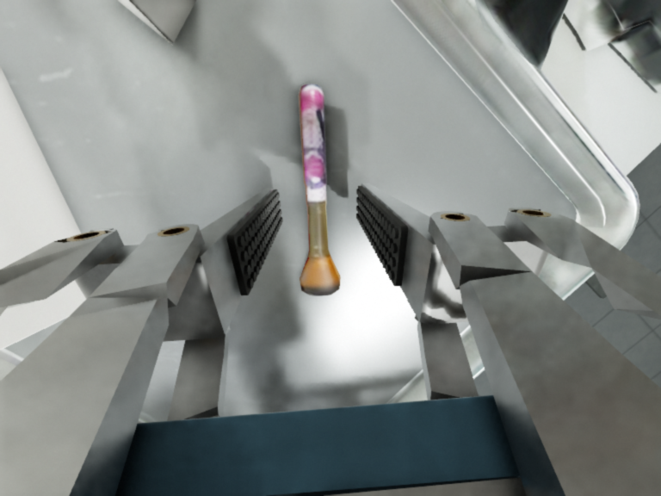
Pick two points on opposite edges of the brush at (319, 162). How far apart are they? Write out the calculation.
Physical size ≈ 14.2 cm
Edge pixels: (319, 85), (320, 296)
Size in the image = √((320 − 319)² + (296 − 85)²) = 211 px
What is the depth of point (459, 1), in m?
0.120
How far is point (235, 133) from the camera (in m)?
0.148
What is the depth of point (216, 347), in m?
0.053
